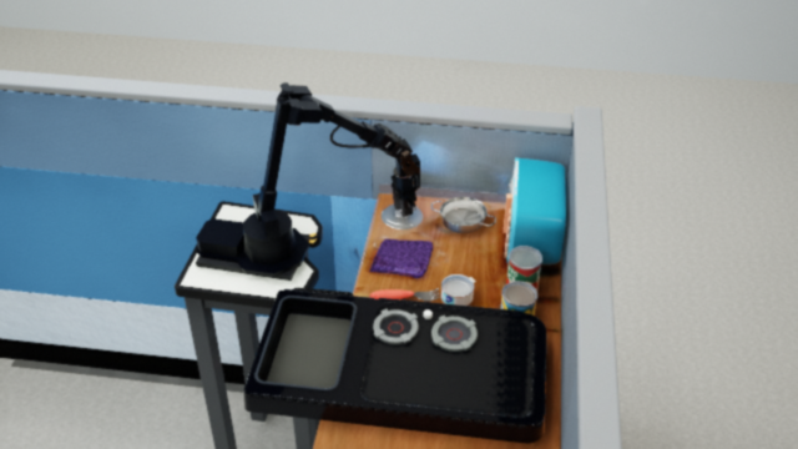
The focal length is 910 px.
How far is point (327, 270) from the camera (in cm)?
229.2
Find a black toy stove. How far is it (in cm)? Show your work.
Pixel: (359, 372)
Edges: (258, 347), (545, 379)
Apparent size = sqrt((545 - 258)^2 + (379 - 347)^2) = 289 px
True size ≈ 52.4 cm
Depth = focal length * true size / apparent size = 910 * 52.4 / 289 = 165.0 cm
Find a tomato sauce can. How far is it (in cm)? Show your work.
Pixel: (524, 266)
Edges: (508, 265), (540, 269)
Apparent size = sqrt((540 - 508)^2 + (269 - 265)^2) = 32 px
True size ≈ 6.4 cm
Depth = focal length * true size / apparent size = 910 * 6.4 / 32 = 182.0 cm
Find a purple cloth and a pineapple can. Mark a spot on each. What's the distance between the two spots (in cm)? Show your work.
Purple cloth: pixel (417, 256), depth ≈ 192.7 cm
Pineapple can: pixel (515, 301), depth ≈ 176.2 cm
Offset across the image ≈ 20.4 cm
Depth offset = 192.7 - 176.2 = 16.5 cm
Straight-line distance = sqrt(offset across the image^2 + depth offset^2) = sqrt(20.4^2 + 16.5^2) = 26.2 cm
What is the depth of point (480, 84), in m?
3.910
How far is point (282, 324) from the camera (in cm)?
176.0
